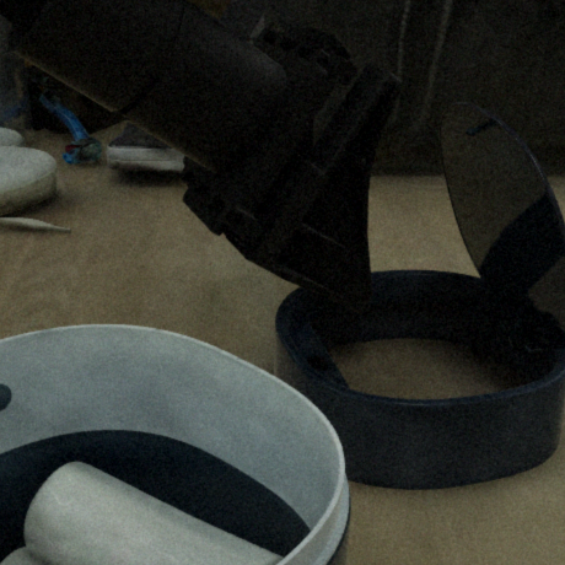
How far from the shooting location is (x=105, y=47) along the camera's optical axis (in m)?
0.330

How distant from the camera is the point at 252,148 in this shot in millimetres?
372

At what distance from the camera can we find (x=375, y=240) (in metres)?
0.617

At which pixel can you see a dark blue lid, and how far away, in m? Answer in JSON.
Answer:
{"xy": [541, 308], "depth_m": 0.388}

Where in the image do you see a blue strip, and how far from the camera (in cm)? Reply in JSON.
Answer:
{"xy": [85, 154], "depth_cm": 77.0}

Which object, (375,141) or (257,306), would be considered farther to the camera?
(257,306)

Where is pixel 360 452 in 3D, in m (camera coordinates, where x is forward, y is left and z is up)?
(0.356, -0.033, -0.072)

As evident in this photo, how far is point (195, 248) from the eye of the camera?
0.601 m

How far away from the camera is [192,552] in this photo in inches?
9.02

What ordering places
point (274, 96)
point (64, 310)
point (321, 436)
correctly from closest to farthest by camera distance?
point (321, 436) < point (274, 96) < point (64, 310)

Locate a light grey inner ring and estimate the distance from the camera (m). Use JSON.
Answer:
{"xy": [123, 396], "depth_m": 0.277}

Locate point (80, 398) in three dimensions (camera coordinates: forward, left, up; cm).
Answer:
(27.6, 6.6, -3.8)

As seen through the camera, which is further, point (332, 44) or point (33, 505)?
point (332, 44)

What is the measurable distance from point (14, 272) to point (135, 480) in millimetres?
308

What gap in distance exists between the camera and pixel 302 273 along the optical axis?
0.407 metres

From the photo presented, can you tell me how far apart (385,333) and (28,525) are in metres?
0.264

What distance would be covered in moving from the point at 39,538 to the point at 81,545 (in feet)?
0.059

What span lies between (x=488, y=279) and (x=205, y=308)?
17.1 centimetres

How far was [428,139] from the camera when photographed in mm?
730

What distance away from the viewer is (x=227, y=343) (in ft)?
1.561
